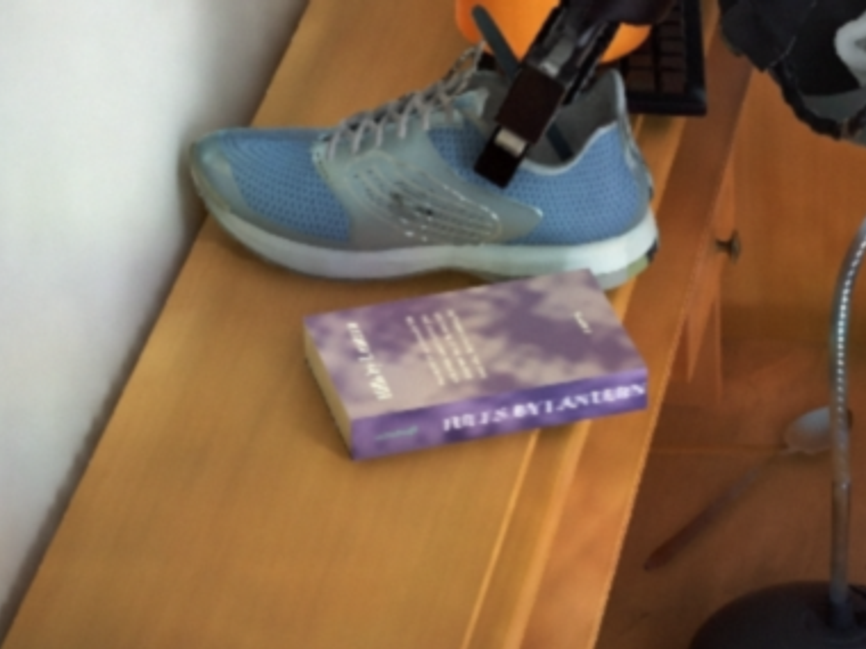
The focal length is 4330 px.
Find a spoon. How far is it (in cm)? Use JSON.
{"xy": [817, 438], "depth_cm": 304.0}
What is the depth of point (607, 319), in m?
2.343
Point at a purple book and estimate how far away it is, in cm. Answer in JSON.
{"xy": [486, 388], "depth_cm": 229.2}
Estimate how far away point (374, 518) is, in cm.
224.3
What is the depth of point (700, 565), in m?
2.925
